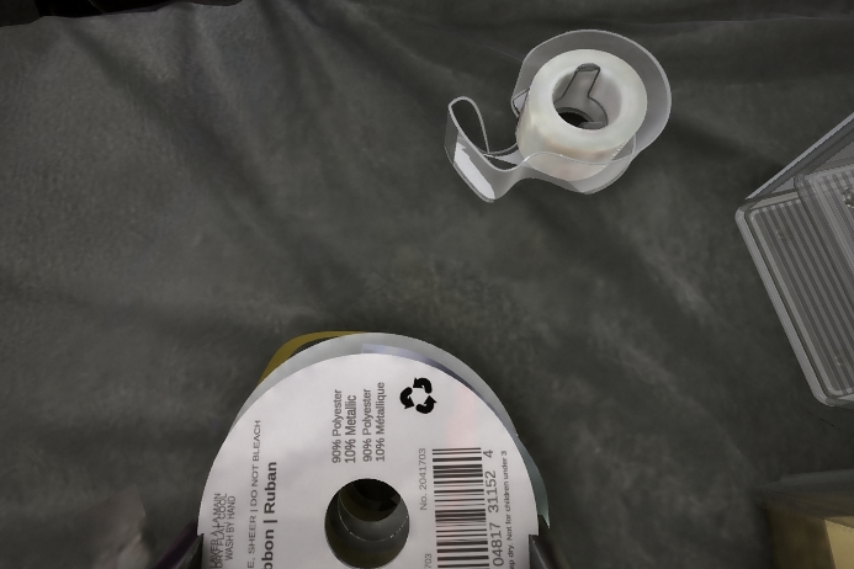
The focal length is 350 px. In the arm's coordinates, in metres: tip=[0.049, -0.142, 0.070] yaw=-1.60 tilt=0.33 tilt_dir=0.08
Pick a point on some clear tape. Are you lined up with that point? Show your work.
Clear tape: pixel (579, 74)
Going straight down, the gripper lands at: (383, 494)
Gap right in the picture ≈ 0.075 m
Gap up in the picture ≈ 0.157 m
Picture right, in the arm's axes = (cos(yaw), sin(yaw)) = (cos(-1.60), sin(-1.60)) = (-0.029, -1.000)
Picture up, in the arm's axes = (-sin(yaw), cos(yaw)) = (1.000, -0.029)
Move = gap right × picture right + gap up × picture up = 0.075 × (-0.029, -1.000) + 0.157 × (1.000, -0.029) = (0.155, -0.080) m
New position = tip + move = (0.049, -0.142) + (0.155, -0.080) = (0.204, -0.222) m
Length of the move = √(0.155² + (-0.080)²) = 0.174 m
Lined up (within 0.02 m)? 0.174 ≥ 0.02, so no
